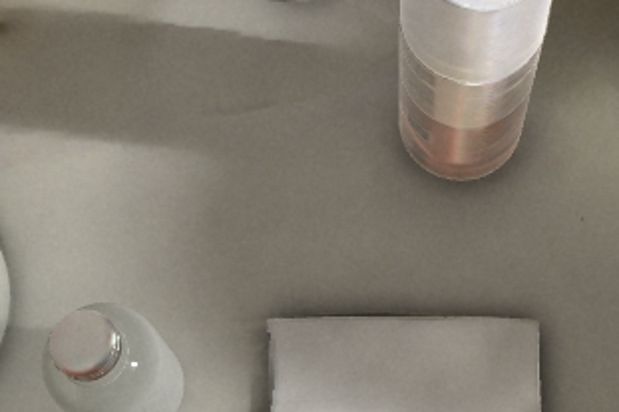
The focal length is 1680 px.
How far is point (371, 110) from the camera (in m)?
0.649
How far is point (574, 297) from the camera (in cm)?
63.1
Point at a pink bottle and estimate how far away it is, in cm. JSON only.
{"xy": [480, 128], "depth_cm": 57.7}
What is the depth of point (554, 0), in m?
0.671
